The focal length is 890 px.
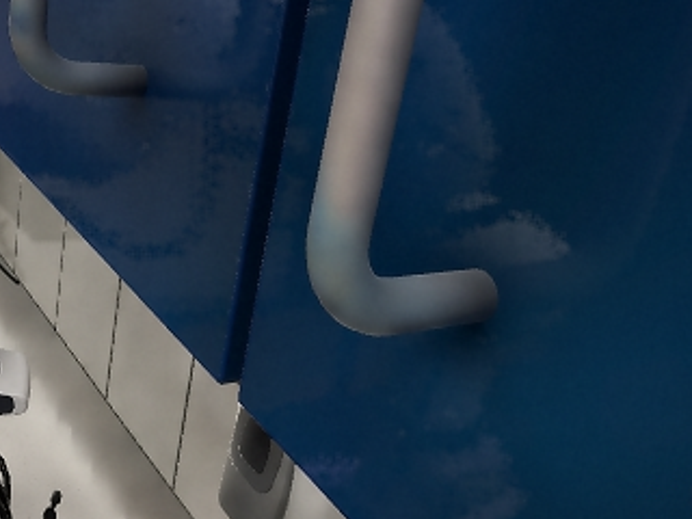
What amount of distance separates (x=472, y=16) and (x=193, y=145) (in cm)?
7.8

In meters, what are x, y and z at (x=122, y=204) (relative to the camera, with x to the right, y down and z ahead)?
(-0.054, -0.013, 0.211)

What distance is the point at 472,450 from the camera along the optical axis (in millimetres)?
126

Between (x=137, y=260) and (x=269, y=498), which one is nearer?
(x=137, y=260)

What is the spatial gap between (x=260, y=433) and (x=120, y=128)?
0.487 meters

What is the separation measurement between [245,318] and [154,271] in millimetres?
35

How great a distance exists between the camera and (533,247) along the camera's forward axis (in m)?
0.115

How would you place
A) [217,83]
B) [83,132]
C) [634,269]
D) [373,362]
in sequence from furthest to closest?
1. [83,132]
2. [217,83]
3. [373,362]
4. [634,269]

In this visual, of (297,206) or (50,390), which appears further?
(50,390)

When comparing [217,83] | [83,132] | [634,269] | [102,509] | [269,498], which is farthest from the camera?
[102,509]

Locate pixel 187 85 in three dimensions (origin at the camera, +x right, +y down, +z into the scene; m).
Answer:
(-0.033, -0.036, 0.181)

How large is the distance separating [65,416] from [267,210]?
3.421ft

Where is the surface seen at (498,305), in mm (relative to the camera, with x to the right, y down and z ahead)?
(20, 6, 121)

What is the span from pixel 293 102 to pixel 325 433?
0.189 feet

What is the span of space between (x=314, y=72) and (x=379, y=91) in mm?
58

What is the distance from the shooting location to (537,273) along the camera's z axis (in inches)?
4.52

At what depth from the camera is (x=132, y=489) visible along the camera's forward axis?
1.026 metres

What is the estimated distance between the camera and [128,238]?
20.9cm

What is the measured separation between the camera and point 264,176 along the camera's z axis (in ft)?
0.537

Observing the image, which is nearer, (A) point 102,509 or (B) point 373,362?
(B) point 373,362

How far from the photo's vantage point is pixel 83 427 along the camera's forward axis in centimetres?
111.5

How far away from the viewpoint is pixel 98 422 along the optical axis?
1.131 metres

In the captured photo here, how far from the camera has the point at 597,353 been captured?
0.356 ft
